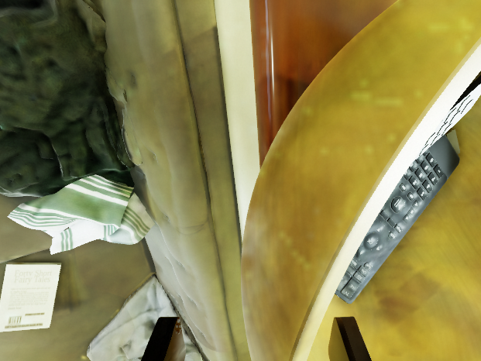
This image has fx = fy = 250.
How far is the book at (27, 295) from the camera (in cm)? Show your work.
Real size ~ 20.2 cm
Opposite edges: (22, 329), (34, 262)
Apparent size = sqrt((34 - 22)**2 + (329 - 262)**2) = 68 px
Depth = focal length * real size / apparent size = 250 * 20.2 / 68 = 74.3 cm
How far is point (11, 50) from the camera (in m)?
0.47
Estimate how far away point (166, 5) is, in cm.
41.1
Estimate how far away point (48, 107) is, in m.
0.52
